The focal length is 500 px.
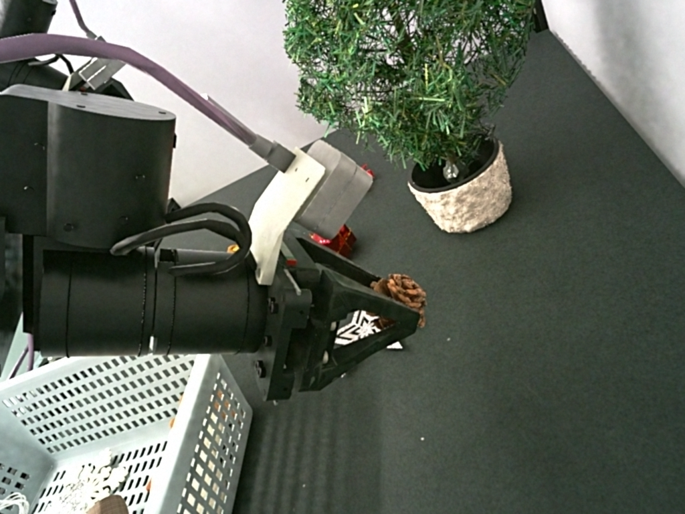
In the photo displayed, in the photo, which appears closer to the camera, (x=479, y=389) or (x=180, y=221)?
(x=479, y=389)

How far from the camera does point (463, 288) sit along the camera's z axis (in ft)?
1.438

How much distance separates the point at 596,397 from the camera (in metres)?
0.315

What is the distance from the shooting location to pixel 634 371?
1.031 ft

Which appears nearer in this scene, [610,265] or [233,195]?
[610,265]

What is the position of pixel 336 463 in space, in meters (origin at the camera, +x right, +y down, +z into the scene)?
(-0.004, 0.155, 0.376)

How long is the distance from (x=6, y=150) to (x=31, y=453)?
0.473m

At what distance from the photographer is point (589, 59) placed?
0.574 m

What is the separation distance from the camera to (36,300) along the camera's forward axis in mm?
227

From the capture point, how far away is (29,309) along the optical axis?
243mm

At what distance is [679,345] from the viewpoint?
0.312 meters

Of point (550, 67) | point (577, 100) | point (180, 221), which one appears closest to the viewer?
point (577, 100)

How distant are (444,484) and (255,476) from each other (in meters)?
0.162

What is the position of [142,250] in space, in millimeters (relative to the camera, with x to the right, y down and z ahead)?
(-102, -3, 255)

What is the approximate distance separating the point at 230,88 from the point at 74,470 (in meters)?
0.629

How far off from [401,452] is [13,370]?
68.9 centimetres

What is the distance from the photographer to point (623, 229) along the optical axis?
397 mm
